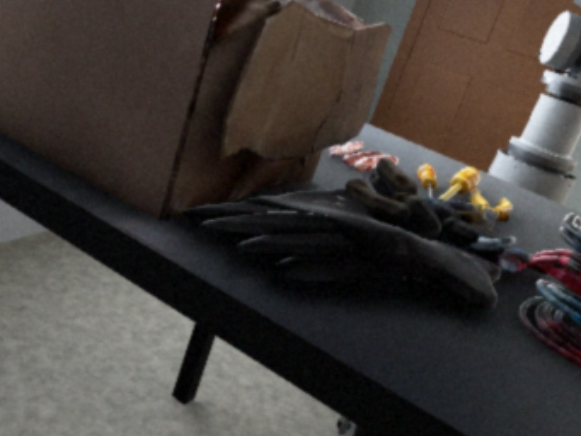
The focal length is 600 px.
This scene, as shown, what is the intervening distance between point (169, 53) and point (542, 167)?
1.03 metres

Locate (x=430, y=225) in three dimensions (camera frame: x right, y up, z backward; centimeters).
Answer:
(11.5, -0.6, -50.3)

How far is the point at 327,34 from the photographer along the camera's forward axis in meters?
0.46

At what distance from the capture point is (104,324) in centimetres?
156.0

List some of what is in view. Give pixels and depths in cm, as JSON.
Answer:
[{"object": "black gloves", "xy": [326, 223], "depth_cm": 44.3}, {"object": "long yellow screwdriver", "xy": [471, 174], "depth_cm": 86.6}, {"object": "cardboard box", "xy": [55, 26], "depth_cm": 42.4}]

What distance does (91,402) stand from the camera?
1.29 metres

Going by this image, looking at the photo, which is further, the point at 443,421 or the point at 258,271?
the point at 258,271

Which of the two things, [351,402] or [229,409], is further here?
[229,409]

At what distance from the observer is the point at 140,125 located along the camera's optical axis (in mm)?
418

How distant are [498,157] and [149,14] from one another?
1.04m

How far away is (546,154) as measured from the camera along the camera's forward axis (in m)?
1.22

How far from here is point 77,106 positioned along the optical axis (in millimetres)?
437

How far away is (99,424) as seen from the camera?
1.24 m

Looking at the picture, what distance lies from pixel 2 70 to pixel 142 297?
52.80 inches

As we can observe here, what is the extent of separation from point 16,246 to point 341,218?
1.56 metres

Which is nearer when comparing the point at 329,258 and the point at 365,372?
the point at 365,372

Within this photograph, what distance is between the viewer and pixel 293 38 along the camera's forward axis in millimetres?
426

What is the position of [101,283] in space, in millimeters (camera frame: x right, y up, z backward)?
(-553, -191, -1732)
